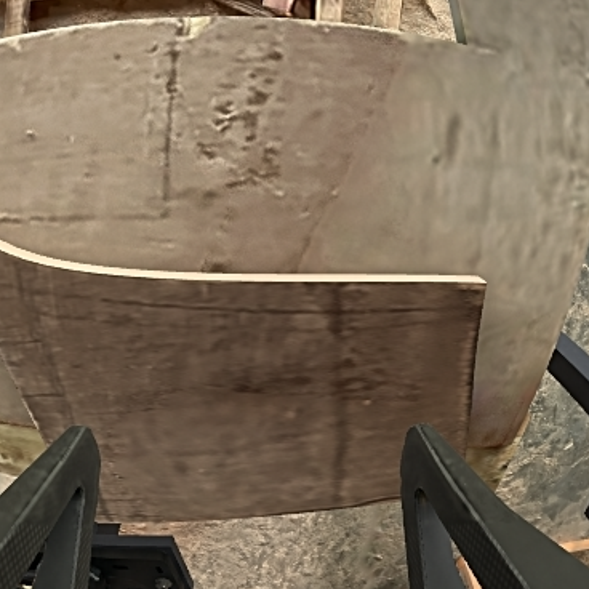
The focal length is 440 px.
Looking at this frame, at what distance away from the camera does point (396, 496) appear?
0.21 metres

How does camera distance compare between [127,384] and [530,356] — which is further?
[530,356]

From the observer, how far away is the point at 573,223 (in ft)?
0.58

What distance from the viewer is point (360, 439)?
0.20 m

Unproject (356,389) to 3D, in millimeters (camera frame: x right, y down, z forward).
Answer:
(27, 41, 186)

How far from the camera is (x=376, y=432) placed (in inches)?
7.70

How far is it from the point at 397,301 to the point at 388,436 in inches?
2.71

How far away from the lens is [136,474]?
0.639 feet

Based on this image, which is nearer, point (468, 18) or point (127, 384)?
point (468, 18)

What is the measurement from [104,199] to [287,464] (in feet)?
0.48

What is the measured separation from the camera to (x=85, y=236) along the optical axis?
6.33 inches

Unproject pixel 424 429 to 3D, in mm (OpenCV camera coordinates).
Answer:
(32, 31, 97)

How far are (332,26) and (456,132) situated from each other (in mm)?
63

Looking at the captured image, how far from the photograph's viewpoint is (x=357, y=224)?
0.556 ft

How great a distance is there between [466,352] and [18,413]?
0.733 ft

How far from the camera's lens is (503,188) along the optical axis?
16.8cm

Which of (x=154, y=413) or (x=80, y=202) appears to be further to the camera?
(x=154, y=413)
